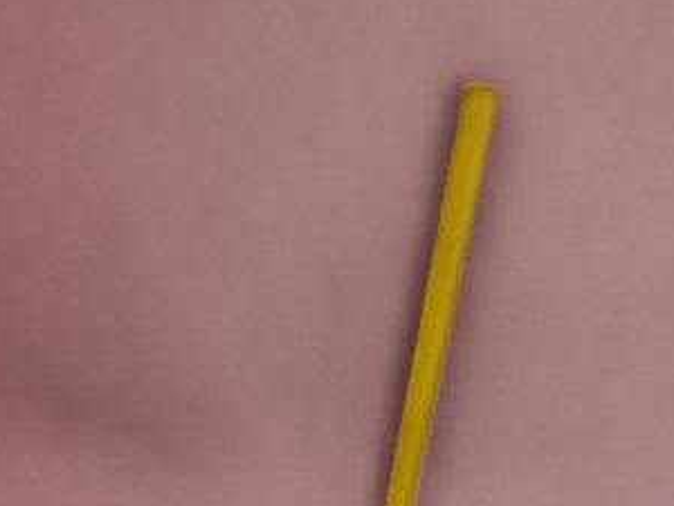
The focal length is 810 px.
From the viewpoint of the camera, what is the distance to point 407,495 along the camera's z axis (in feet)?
0.676

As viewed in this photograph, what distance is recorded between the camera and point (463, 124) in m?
0.176

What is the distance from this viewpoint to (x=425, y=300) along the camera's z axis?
0.191 m

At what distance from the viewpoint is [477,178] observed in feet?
0.588

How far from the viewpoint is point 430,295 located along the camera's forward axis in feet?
0.621
